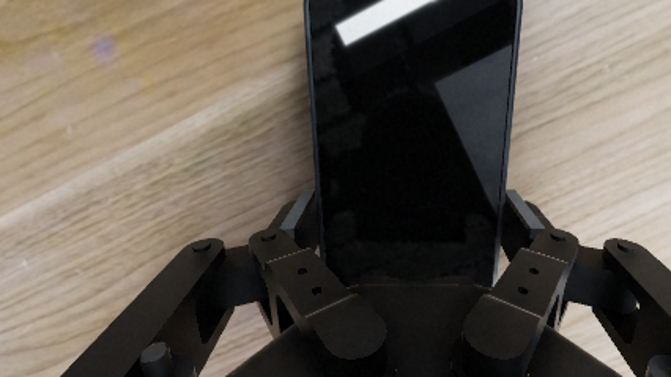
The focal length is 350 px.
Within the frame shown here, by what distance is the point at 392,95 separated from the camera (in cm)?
12.7

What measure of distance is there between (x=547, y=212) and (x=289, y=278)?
0.473 feet

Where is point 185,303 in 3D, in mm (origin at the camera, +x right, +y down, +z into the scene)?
(-35, 27, 98)

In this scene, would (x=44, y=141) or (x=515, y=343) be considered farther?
(x=44, y=141)

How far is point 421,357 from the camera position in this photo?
0.072m

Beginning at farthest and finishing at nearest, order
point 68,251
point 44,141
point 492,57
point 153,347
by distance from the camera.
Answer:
point 68,251 → point 44,141 → point 492,57 → point 153,347

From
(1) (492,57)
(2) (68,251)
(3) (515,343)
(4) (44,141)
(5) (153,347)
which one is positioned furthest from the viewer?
(2) (68,251)

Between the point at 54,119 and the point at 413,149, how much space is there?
18.2cm

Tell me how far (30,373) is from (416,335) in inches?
11.51

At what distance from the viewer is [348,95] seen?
13.1 centimetres

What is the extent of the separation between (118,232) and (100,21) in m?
0.110

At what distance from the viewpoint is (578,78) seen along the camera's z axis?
0.141 m

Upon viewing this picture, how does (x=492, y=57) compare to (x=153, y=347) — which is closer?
(x=153, y=347)

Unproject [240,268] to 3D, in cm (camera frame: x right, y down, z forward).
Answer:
(-2.7, 2.3, 11.6)

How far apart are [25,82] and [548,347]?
24.5cm

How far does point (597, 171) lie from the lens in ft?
0.507

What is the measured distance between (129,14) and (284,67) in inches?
2.88

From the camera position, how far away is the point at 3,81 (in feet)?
0.650

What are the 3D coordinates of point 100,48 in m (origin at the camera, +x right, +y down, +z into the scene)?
(-0.107, -0.068, 0.182)

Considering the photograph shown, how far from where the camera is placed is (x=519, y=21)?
0.354ft

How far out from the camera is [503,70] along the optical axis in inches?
4.55

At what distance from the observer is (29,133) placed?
20.7 centimetres
